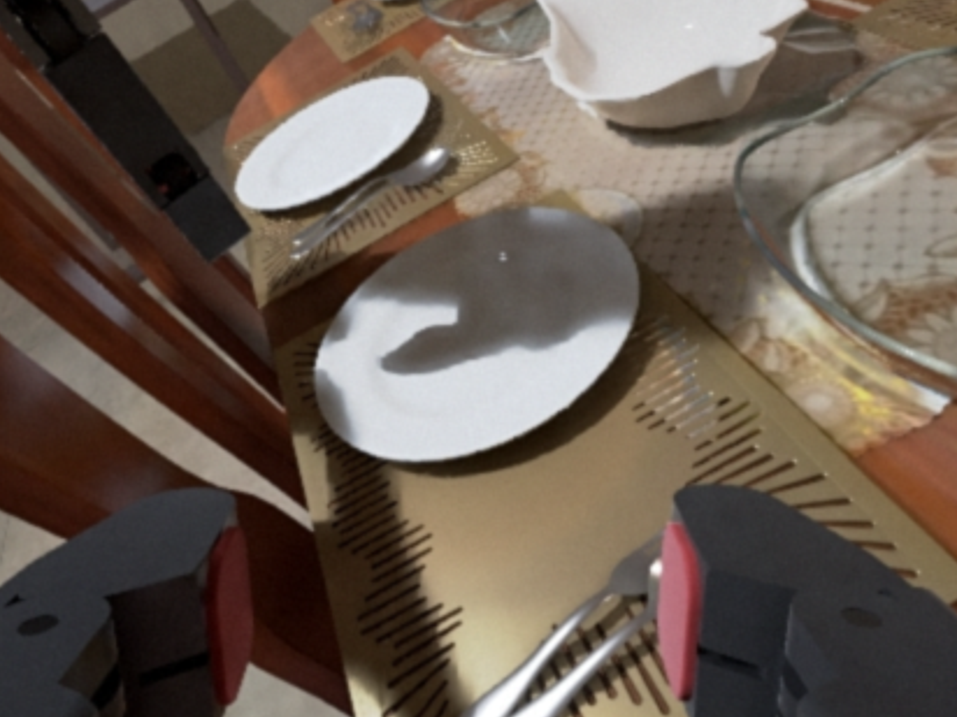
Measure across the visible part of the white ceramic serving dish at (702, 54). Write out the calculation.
True size ≈ 20.6 cm
Opposite edges: (548, 67), (789, 25)
Apparent size = √((789 - 548)² + (67 - 25)²) = 245 px
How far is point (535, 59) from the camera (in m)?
0.83
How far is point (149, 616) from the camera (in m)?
0.13
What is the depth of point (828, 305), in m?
0.37
